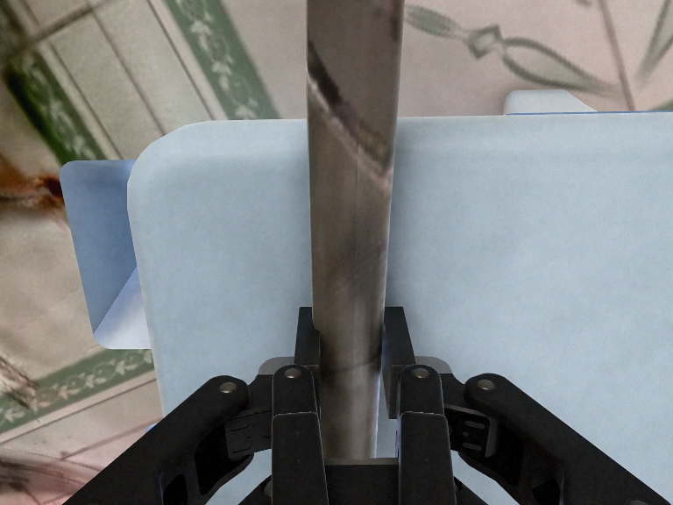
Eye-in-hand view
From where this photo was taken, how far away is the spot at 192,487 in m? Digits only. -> 0.138
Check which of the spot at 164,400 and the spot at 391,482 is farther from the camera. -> spot at 164,400
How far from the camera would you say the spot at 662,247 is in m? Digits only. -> 0.196
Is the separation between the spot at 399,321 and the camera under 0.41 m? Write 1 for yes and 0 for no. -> 1
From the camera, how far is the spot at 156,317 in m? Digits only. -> 0.212
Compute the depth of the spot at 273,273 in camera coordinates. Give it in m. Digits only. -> 0.203
